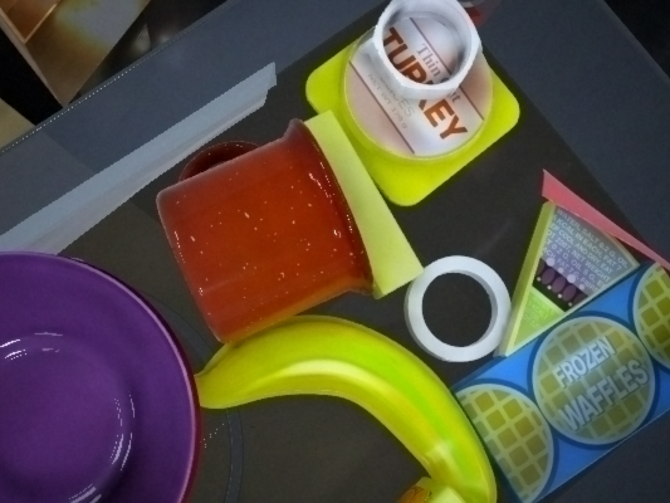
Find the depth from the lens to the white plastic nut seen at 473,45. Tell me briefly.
Estimated at 17.3 inches.

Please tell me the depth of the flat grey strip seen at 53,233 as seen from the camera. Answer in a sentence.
The flat grey strip seen at 53,233 sits about 16.0 inches away.

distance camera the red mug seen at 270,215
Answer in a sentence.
I'd estimate 14.1 inches.

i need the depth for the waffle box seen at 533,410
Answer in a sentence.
I'd estimate 16.6 inches.

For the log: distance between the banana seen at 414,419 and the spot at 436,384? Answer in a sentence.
It comes to 0.8 inches.

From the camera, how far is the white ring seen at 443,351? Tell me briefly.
Roughly 17.0 inches from the viewpoint.

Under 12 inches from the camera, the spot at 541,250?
no

